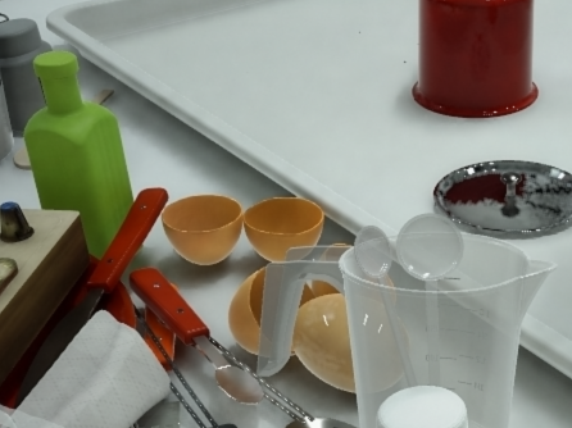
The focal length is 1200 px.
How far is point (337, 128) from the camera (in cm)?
82.2
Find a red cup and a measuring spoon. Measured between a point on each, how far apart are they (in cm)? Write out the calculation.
Red cup: at (495, 76), depth ≈ 82.4 cm
Measuring spoon: at (375, 268), depth ≈ 52.0 cm
Difference in the image plane ≈ 15.8 cm
Depth difference = 82.4 − 52.0 = 30.4 cm
Straight-line distance = √(difference in the image plane² + depth difference²) = √(15.8² + 30.4²) = 34.3 cm
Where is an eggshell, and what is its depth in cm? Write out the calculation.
Location: (194, 224)
Edge pixels: (164, 230), (241, 230)
Span in the image = 241 − 164 = 77 px
Physical span ≈ 4.1 cm
Depth = focal length × physical span / span in the image = 1200 × 4.1 / 77 = 63.9 cm
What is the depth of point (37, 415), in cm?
52.1
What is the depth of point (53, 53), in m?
0.628
